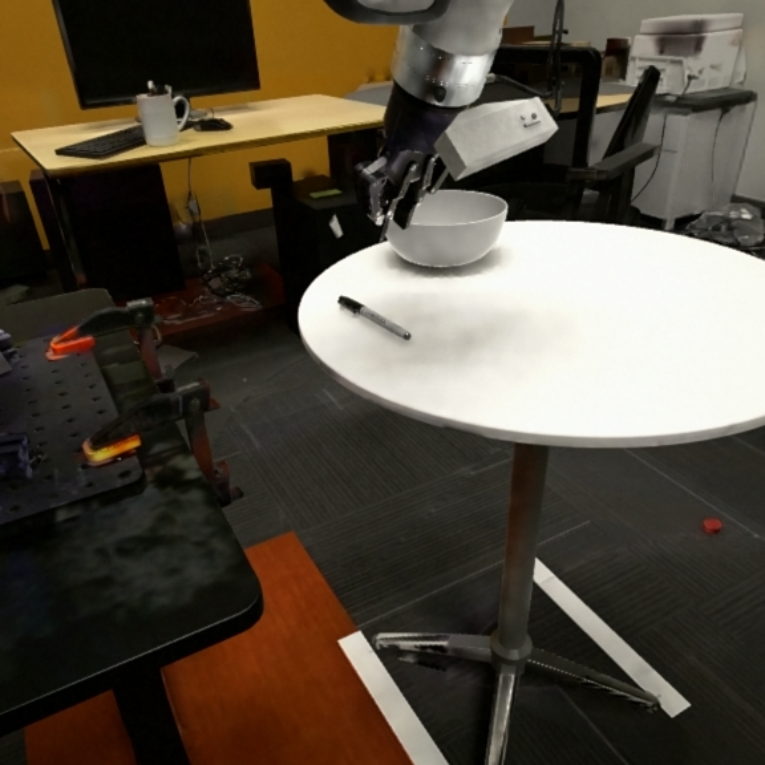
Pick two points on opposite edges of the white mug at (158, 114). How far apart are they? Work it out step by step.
Physical size ≈ 13.0 cm
Opposite edges: (139, 114), (189, 114)
Size in pixels = 189 - 139 = 50 px
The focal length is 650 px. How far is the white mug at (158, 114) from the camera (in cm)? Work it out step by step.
Distance from the camera = focal length * physical size / size in pixels = 650 * 13.0 / 50 = 169.0 cm
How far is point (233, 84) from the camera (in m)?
2.205
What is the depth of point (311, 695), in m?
1.166
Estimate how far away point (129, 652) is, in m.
0.367
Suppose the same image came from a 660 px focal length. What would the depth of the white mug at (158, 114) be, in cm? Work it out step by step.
Distance from the camera = focal length * physical size / size in pixels = 660 * 13.0 / 50 = 171.6 cm
